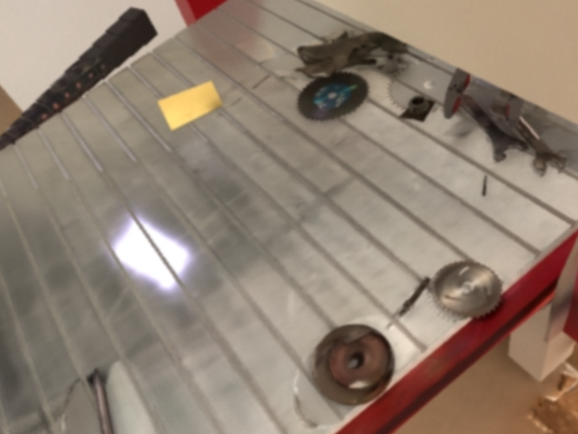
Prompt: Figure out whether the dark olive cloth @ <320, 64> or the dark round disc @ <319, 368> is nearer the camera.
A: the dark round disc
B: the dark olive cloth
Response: A

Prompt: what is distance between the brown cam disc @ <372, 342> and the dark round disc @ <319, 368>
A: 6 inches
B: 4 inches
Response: B

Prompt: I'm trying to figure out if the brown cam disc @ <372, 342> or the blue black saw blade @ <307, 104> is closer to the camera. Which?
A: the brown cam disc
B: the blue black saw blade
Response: A

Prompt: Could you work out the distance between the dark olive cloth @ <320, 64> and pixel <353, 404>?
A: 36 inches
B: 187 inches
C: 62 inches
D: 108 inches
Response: A

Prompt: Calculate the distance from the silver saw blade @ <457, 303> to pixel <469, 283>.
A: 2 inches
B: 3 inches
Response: A

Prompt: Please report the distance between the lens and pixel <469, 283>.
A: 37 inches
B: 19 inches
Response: A

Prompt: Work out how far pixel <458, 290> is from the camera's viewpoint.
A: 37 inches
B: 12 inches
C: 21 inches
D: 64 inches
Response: A

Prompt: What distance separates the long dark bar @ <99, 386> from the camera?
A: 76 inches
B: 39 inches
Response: B

